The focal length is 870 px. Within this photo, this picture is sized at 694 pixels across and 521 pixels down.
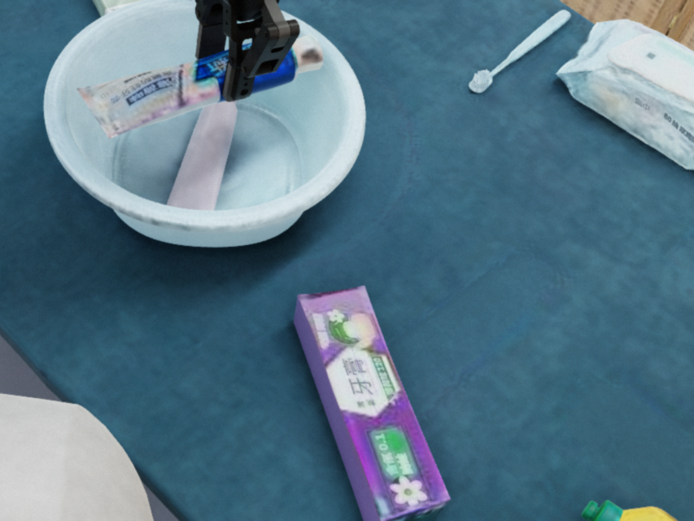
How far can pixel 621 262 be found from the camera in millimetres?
789

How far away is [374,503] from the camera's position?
1.943 feet

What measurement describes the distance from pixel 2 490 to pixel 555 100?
0.773m

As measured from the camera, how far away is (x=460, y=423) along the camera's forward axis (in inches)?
26.65

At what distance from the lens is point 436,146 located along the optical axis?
2.750ft

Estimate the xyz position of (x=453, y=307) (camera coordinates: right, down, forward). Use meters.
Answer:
(0.091, 0.040, 0.737)

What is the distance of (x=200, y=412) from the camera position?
0.654 meters

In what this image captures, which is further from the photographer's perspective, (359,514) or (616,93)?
(616,93)

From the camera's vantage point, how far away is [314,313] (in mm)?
670

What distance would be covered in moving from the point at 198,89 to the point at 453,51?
34.8 centimetres

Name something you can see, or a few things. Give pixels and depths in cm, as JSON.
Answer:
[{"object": "toothbrush", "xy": [542, 32], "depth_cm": 94.3}, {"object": "purple toothpaste box", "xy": [391, 475], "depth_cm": 60.5}]

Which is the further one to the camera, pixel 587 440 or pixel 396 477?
pixel 587 440

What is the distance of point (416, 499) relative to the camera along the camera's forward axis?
1.959ft

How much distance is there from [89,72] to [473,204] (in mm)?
357

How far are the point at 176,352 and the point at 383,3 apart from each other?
1.553ft

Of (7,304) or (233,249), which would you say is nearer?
(7,304)

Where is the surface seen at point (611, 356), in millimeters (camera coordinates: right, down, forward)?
(224, 82, 730)

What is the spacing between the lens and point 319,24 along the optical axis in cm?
91.4
